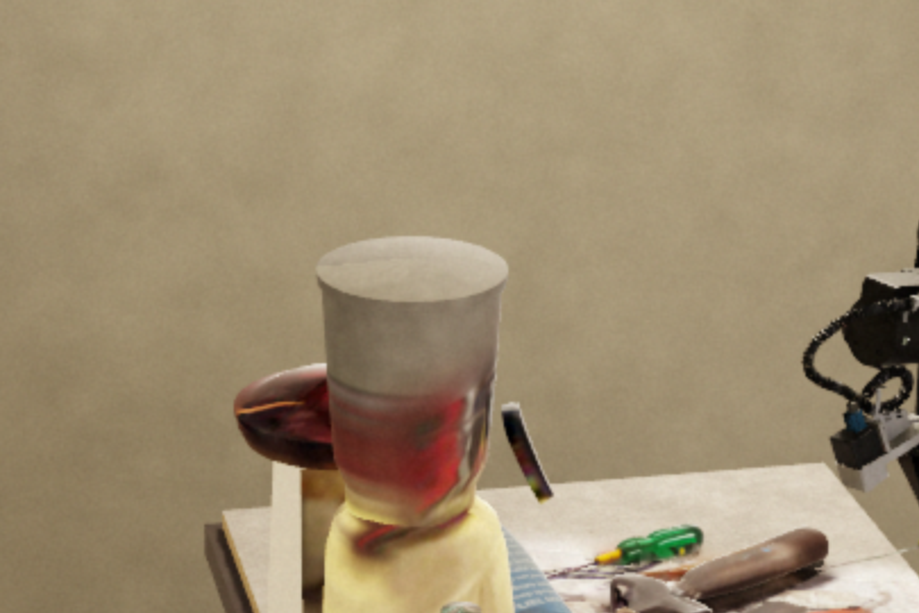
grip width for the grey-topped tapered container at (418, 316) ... 12 centimeters
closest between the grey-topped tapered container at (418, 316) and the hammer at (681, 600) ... the grey-topped tapered container
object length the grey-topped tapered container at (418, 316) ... 21 centimeters
